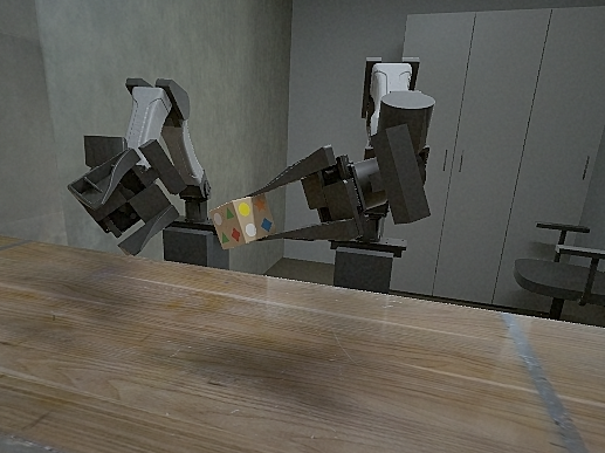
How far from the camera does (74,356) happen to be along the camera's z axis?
1.449 ft

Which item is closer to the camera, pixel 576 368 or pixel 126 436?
pixel 126 436

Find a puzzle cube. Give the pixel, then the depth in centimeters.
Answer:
(229, 221), 41.8 centimeters

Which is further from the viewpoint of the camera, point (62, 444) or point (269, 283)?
point (269, 283)

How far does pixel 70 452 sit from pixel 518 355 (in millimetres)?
528

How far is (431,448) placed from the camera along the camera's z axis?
335mm

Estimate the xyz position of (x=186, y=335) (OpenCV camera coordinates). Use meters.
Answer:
(-0.161, 0.151, 0.502)

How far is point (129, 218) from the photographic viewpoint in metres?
0.56

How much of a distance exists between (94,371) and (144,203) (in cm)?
24.5

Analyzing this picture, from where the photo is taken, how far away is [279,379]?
1.377ft

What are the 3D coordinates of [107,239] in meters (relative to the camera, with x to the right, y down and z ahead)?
(-0.753, 0.051, 1.402)

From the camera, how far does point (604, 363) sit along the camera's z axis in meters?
0.49

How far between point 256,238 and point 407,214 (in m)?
0.17

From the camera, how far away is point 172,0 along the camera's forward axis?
164.2cm

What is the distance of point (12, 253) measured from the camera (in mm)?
788

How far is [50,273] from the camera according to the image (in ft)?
2.27

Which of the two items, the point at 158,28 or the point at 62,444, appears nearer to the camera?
the point at 62,444

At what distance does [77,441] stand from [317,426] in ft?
0.72
